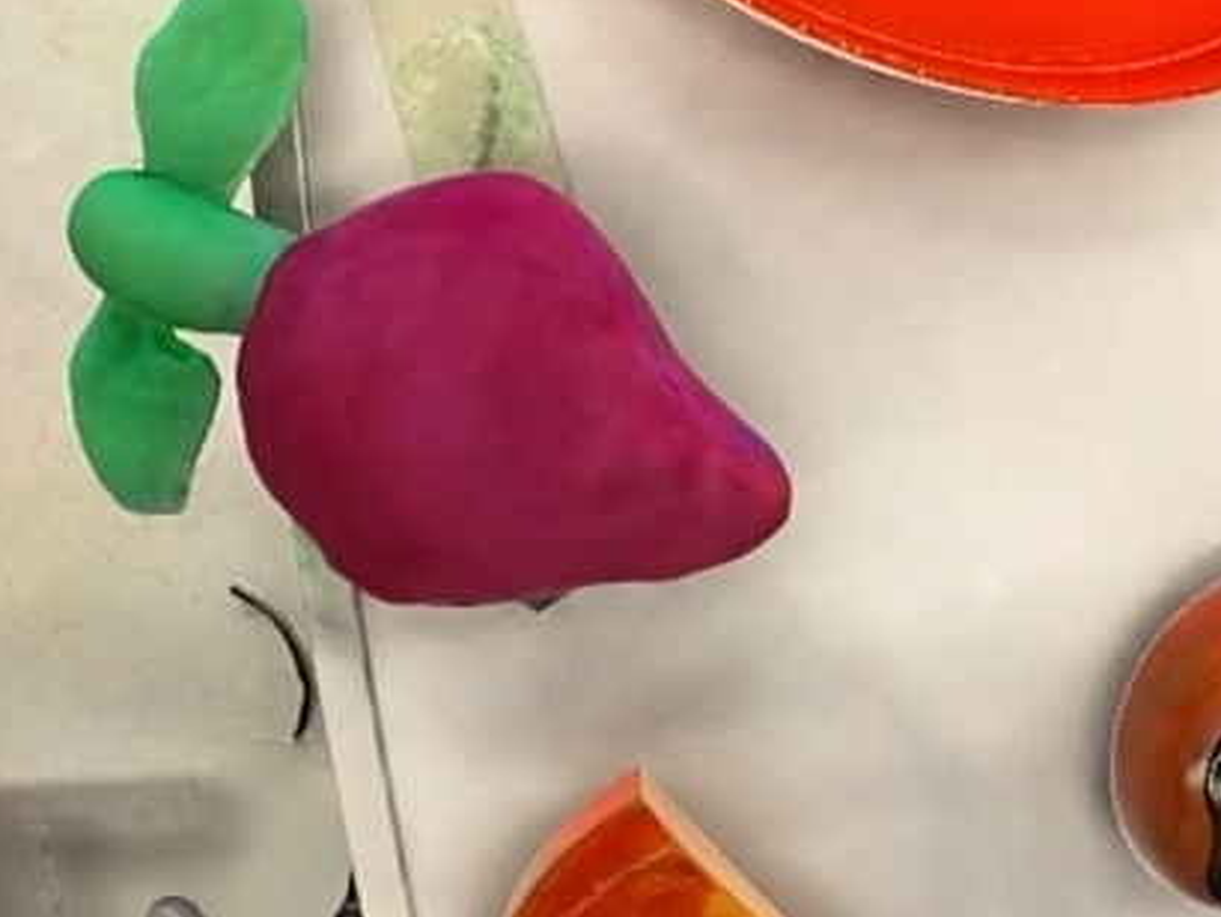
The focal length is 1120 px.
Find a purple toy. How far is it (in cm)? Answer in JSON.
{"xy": [457, 442], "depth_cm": 12.8}
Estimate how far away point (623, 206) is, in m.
0.169
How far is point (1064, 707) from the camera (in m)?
0.181
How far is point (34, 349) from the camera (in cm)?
97.4
